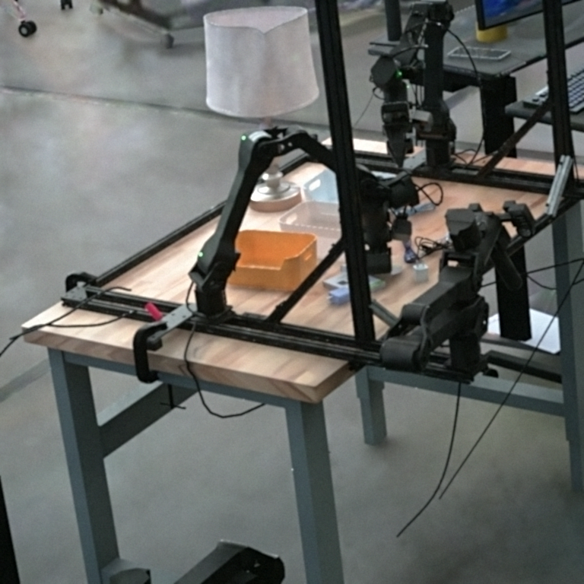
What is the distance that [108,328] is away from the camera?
4516 mm

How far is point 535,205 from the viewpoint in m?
4.883

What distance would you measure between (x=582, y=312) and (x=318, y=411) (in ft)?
3.723

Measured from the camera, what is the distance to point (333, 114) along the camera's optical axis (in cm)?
408.8

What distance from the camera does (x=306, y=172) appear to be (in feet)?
17.219

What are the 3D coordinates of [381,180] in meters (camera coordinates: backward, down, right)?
(-4.504, -0.234, 0.188)

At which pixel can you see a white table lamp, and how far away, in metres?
(277, 46), 4.821 metres

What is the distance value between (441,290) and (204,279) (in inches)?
26.30

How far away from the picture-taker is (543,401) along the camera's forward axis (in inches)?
209.04

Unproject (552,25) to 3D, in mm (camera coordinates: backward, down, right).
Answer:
(-4741, -590, 577)

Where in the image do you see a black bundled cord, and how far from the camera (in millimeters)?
(427,249), 4683 millimeters

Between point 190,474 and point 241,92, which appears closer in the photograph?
point 241,92

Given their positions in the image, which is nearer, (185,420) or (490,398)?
(490,398)

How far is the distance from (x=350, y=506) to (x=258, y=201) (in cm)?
88.0

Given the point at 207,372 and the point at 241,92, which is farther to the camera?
the point at 241,92

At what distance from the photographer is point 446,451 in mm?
5621

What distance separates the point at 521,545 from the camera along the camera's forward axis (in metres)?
5.145

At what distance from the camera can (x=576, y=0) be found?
5.567 m

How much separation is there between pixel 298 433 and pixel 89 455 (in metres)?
0.637
